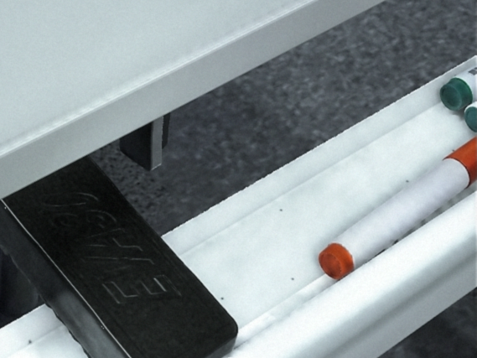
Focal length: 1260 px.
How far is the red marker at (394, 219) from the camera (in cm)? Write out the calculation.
Actual size ≈ 1.7 cm
Edges: (383, 204), (404, 233)
Size in pixels = √((404 − 383)² + (233 − 204)²) = 36 px
Depth = focal length × actual size ÷ size in pixels = 1260 × 1.7 ÷ 36 = 59.5 cm
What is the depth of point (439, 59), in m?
1.895
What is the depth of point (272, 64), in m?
1.853
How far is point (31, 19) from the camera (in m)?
0.294
